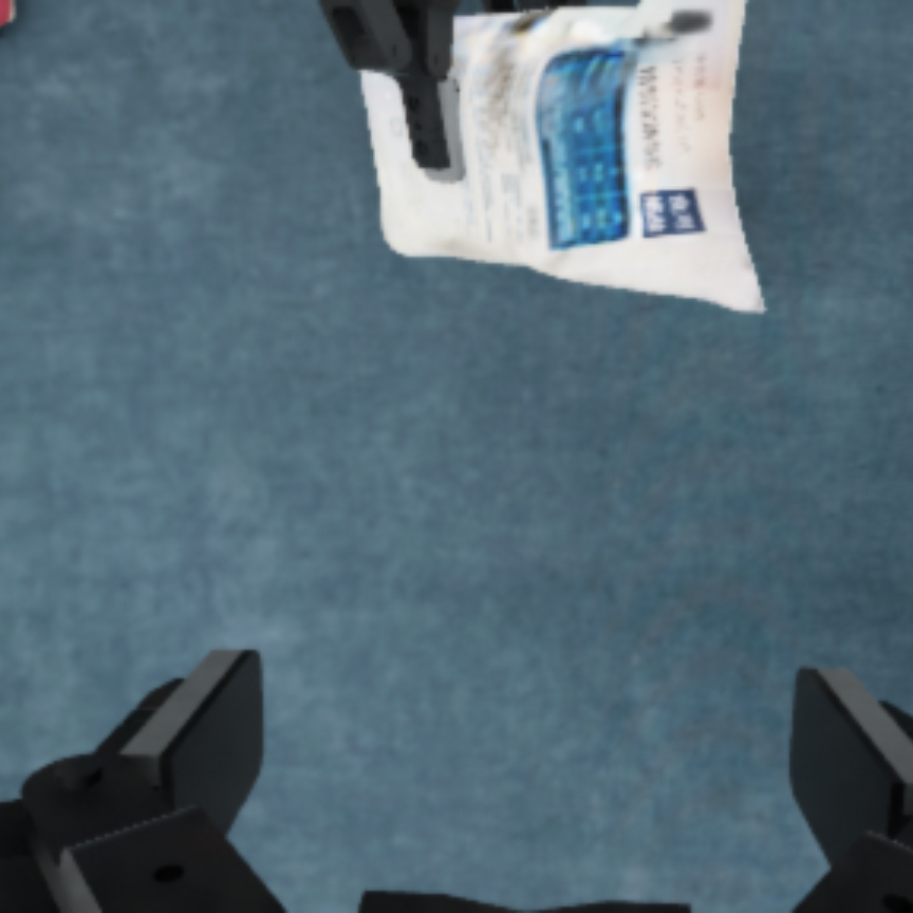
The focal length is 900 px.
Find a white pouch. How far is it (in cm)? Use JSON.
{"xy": [584, 131], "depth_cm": 31.1}
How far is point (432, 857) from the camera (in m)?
0.528
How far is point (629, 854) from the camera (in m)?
0.522
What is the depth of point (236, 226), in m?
0.472
